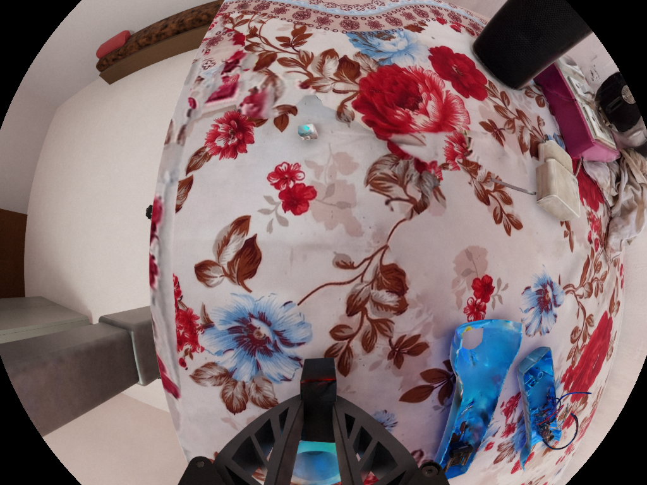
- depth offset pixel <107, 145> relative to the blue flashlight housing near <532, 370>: 34.0 inches
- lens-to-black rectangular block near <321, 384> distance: 3.7 inches
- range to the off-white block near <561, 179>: 4.8 inches
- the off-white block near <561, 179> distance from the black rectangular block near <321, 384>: 9.2 inches
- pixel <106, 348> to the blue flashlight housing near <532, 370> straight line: 20.1 inches
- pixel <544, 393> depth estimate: 4.9 inches
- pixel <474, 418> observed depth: 5.0 inches
